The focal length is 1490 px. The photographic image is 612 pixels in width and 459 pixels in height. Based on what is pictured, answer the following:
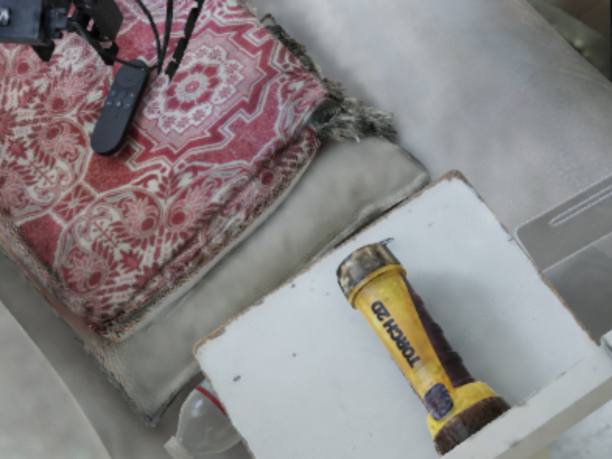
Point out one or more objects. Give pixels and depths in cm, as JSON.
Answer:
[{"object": "black remote control", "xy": [125, 95], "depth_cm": 153.4}]

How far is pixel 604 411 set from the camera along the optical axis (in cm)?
111.5

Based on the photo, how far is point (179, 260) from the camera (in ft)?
4.81

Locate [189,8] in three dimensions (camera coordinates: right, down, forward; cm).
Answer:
(-12.3, -23.3, 158.1)

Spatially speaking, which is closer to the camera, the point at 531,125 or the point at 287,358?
the point at 287,358

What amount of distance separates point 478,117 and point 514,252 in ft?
1.17

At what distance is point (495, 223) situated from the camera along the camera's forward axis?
1201 mm

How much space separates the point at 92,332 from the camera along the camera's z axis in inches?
59.07

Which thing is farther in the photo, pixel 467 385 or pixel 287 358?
pixel 287 358

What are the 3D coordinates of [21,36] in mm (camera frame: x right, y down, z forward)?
(-238, -161, 1255)

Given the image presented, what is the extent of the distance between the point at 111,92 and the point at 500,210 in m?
0.42

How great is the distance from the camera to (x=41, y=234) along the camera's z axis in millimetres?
1504

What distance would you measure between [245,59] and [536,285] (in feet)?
1.61

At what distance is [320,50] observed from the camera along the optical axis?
5.384 ft

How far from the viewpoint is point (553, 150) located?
1.48 meters

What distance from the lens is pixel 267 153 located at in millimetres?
1480

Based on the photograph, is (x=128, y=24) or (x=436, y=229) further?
(x=128, y=24)

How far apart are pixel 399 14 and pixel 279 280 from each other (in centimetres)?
33.0
